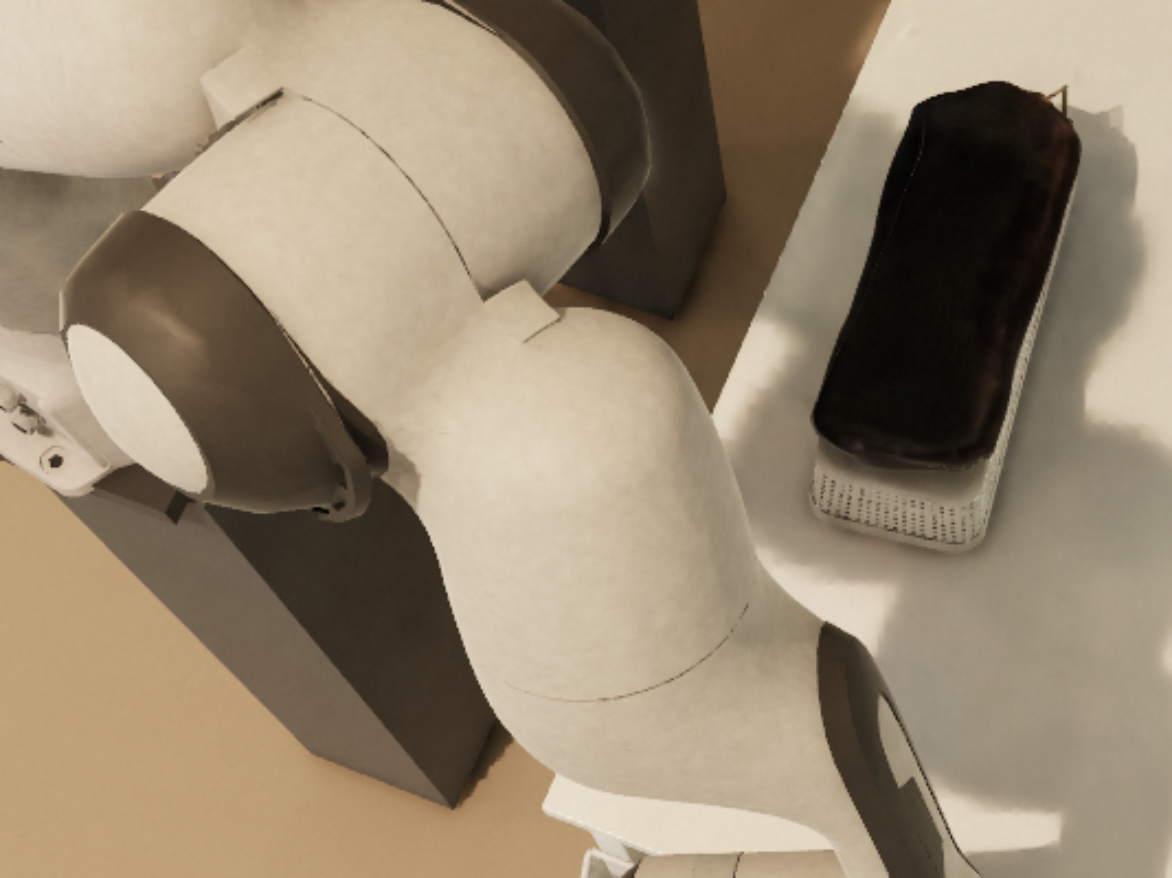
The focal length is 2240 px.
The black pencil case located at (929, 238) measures 9.5 centimetres across.
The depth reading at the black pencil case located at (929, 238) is 115.2 centimetres.
